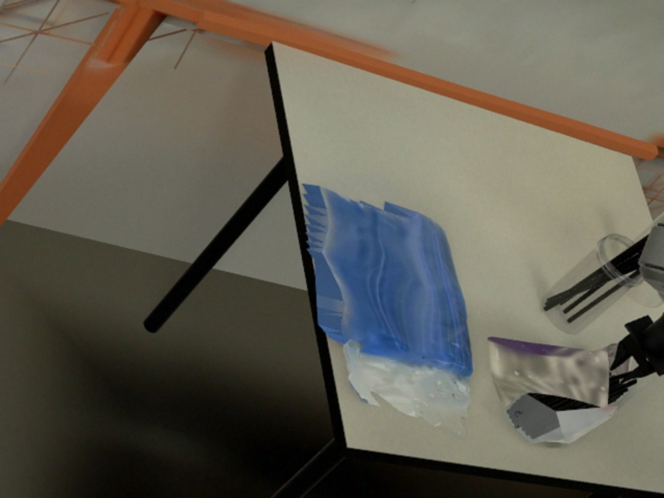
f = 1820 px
how much farther is the spot at [625, 138] compared to the spot at [568, 405]
I need it in metres. Answer in JSON.
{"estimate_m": 0.59}
Judge whether the clear jar at [595, 288] lies more than 4 meters away from the camera. Answer in JSON.
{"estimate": false}
How far does the camera sit from the spot at [34, 132] (metres)? Answer in JSON.
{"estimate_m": 3.37}
Is the spot at [330, 217] in excess of 1 meter from the lens? Answer in JSON.
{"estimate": true}
distance camera the spot at [10, 74]
I need it in metres. Answer in JSON.
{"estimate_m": 3.22}
Estimate how far from the lens the spot at [387, 245] is. I need it in metres. Answer in JSON.
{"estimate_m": 3.01}
how far away is the clear jar at [595, 288] from the spot at [10, 74]
I need it in metres. Answer in JSON.
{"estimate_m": 1.09}
Tell me the distance between the spot at [330, 217] and the spot at [568, 405]. I need it in metres. Answer in JSON.
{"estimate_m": 0.50}
